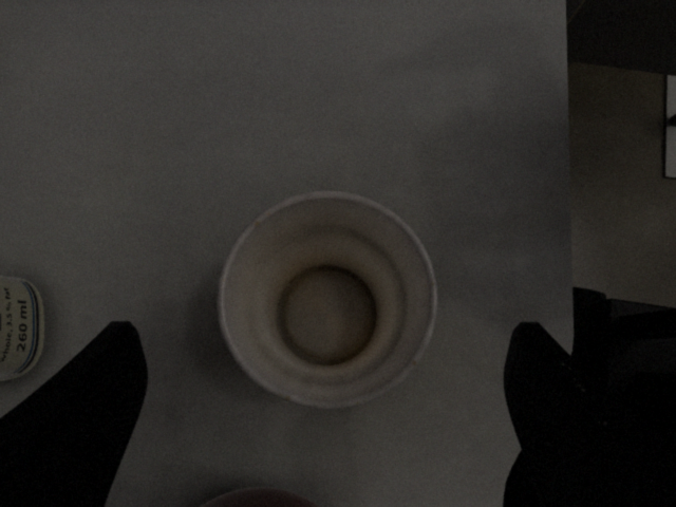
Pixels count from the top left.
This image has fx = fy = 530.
> Relative to the camera, is the point at (87, 462) farther off than the point at (258, 336)?
No
> If you measured from the camera, would the point at (128, 179) or the point at (593, 171) be closer?
That would be the point at (128, 179).
> Depth to the point at (11, 233), please. Measure in cm. Round it.
26 centimeters.
> Is the separation between the point at (652, 67) and the camera under 40 centimeters?
No
> what is distance of the point at (501, 126) to the camera
Measure in cm. Round it.
Around 28 centimeters.
